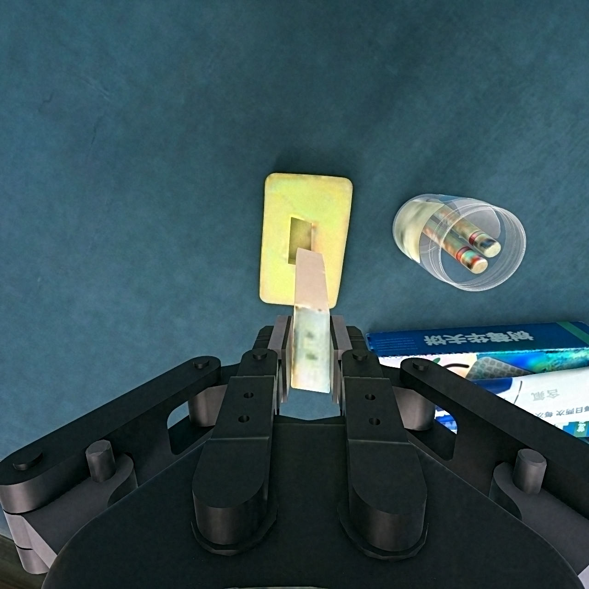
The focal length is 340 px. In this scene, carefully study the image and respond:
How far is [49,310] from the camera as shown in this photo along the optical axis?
353 millimetres

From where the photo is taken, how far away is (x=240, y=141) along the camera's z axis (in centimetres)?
29.5

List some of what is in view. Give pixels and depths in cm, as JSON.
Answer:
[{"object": "stick", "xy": [479, 239], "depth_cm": 23.1}, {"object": "small block", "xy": [308, 308], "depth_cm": 13.5}]

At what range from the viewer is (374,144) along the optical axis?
0.957 ft

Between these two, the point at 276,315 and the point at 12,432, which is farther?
the point at 12,432

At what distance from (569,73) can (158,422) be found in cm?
37.5

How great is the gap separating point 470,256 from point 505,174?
11.8cm

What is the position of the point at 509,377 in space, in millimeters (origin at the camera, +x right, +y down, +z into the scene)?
(191, 74, 303)

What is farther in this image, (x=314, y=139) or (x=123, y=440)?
(x=314, y=139)

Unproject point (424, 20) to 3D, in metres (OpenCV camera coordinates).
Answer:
(0.100, -0.211, 0.262)

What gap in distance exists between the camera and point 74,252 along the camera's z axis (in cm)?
33.2

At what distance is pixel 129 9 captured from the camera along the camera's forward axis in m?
0.27

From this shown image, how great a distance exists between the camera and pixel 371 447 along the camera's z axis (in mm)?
63

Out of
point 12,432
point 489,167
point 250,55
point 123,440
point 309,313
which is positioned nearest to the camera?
point 123,440

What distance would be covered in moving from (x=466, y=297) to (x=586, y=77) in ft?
0.65

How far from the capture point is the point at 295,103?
284 mm

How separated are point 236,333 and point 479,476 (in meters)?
0.29

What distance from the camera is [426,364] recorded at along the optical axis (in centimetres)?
10.4
